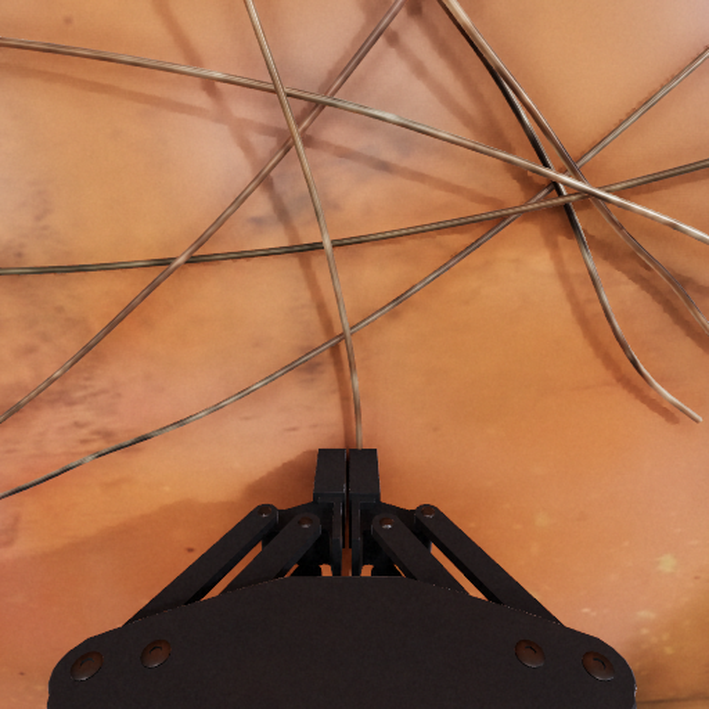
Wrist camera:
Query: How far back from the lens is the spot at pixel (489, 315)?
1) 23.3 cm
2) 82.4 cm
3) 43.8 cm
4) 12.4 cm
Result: 4
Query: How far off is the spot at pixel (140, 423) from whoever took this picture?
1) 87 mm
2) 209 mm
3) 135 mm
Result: 3
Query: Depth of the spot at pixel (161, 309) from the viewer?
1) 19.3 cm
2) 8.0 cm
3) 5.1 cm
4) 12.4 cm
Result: 4
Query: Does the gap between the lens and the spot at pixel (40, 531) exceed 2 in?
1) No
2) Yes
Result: 2
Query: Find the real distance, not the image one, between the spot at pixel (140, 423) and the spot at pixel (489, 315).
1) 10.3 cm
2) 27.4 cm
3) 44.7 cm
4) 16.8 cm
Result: 1
